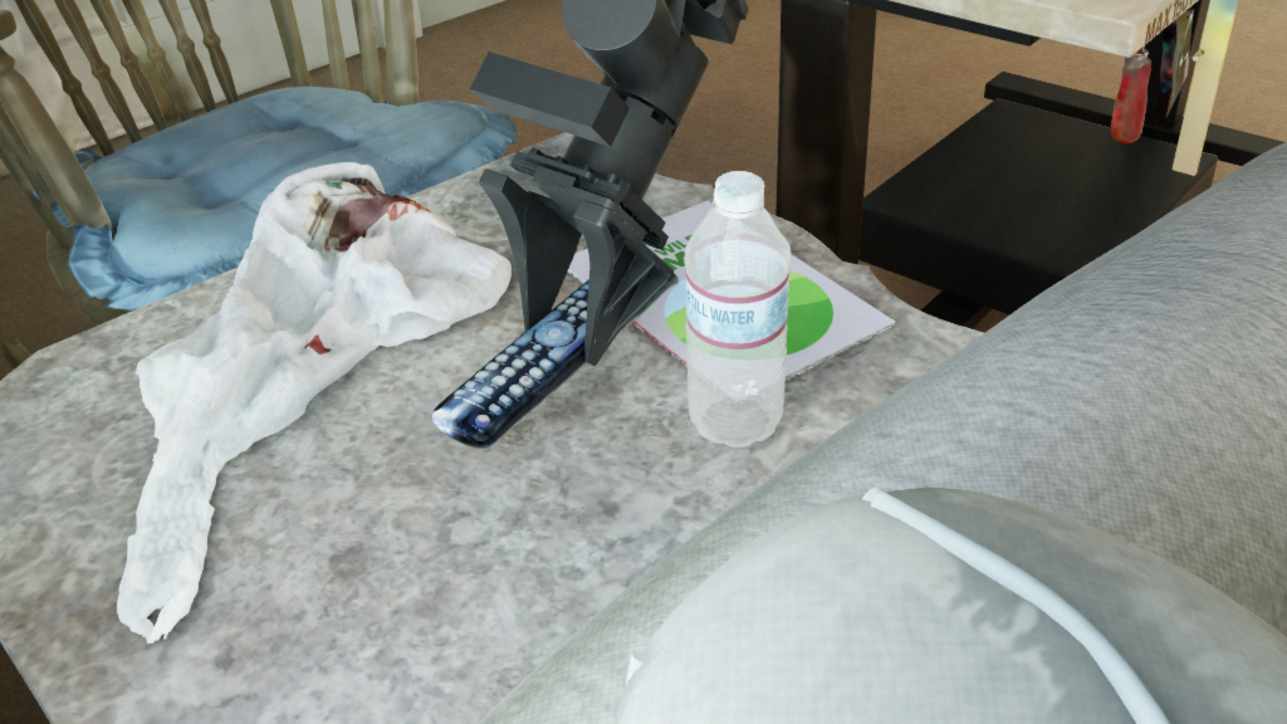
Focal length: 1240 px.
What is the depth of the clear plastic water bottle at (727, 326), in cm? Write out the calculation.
Real span ≈ 6.2 cm
Edge pixels: (686, 326), (786, 328)
Apparent span = sqrt((786 - 686)^2 + (328 - 326)^2) = 100 px
Depth = focal length * real span / apparent span = 1240 * 6.2 / 100 = 76.9 cm
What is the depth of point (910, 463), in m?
0.589
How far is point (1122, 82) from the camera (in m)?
1.125
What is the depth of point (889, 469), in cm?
58.9
